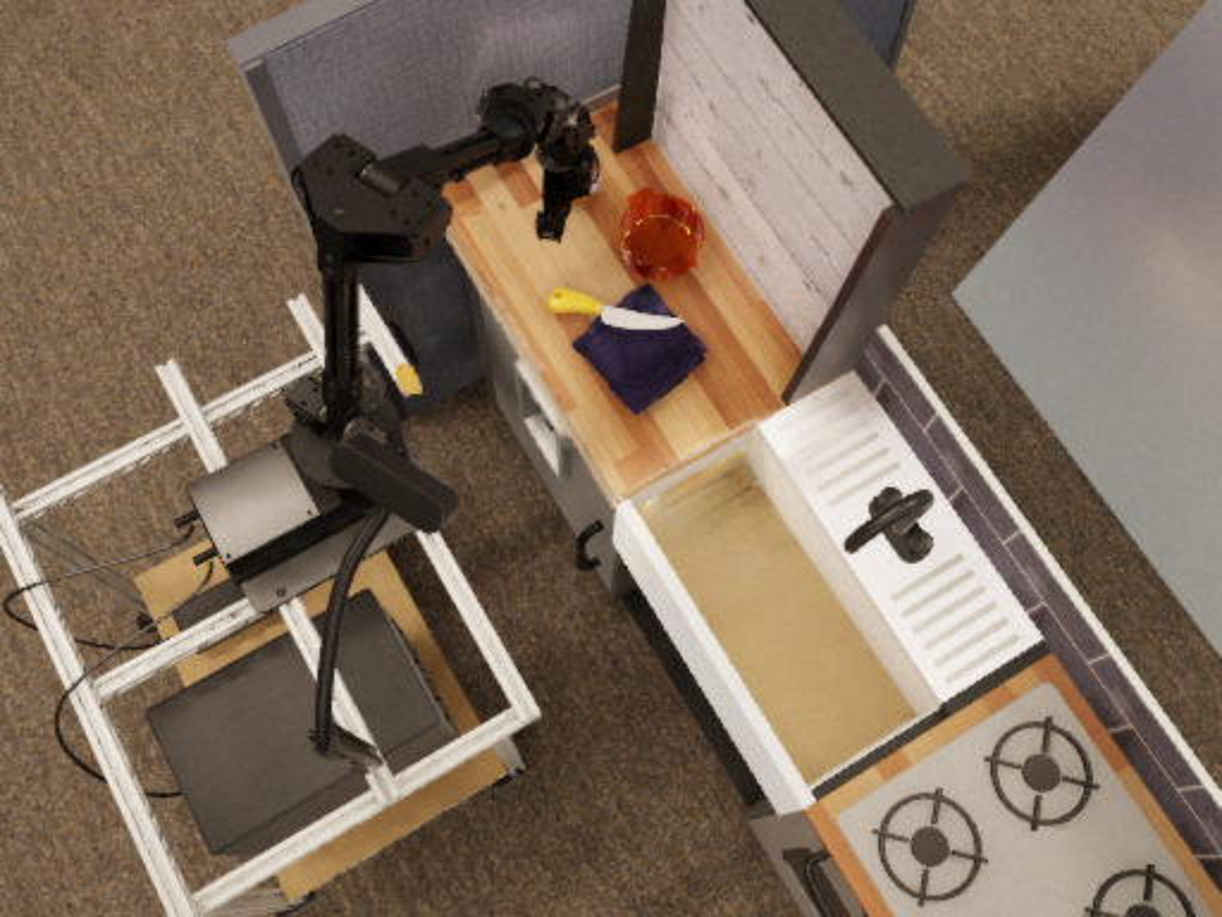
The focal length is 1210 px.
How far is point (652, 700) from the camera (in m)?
1.643
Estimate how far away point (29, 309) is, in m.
1.800
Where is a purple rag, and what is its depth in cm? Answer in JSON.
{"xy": [643, 354], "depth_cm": 122.0}
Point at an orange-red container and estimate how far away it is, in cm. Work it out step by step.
Pixel: (655, 230)
Edge pixels: (648, 279), (672, 196)
Span in the image = √((672 - 648)² + (279 - 196)²) = 86 px
True span ≈ 9.1 cm
Distance = focal length · true span / span in the image = 1210 · 9.1 / 86 = 128.0 cm
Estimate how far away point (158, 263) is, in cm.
182.9
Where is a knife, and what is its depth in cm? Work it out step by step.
Pixel: (583, 302)
Edge pixels: (549, 298), (674, 327)
Span in the image = √((674 - 549)² + (327 - 298)²) = 128 px
True span ≈ 13.0 cm
Distance = focal length · true span / span in the image = 1210 · 13.0 / 128 = 122.9 cm
